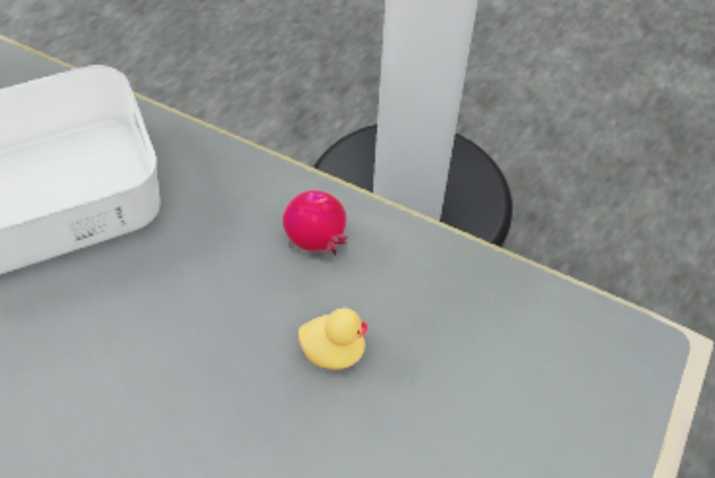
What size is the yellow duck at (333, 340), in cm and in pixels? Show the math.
Physical size ≈ 7.4 cm
Edges: (304, 353), (367, 327)
Size in the image = √((367 - 304)² + (353 - 327)²) = 68 px
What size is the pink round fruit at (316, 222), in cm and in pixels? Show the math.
Physical size ≈ 7.4 cm
Edges: (283, 222), (347, 222)
Size in the image = 347 - 283 = 64 px
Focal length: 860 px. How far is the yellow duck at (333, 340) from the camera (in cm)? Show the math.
Distance from the camera = focal length · physical size / size in the image = 860 · 7.4 / 68 = 93.6 cm
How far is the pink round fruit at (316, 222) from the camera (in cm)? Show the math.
Distance from the camera = focal length · physical size / size in the image = 860 · 7.4 / 64 = 99.4 cm
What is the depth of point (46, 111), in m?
1.089
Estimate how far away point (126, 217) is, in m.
1.006
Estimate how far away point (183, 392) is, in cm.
92.2
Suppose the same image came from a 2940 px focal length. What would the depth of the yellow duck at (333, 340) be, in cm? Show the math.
Distance from the camera = focal length · physical size / size in the image = 2940 · 7.4 / 68 = 319.9 cm
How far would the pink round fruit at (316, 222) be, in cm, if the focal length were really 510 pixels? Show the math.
Distance from the camera = focal length · physical size / size in the image = 510 · 7.4 / 64 = 59.0 cm
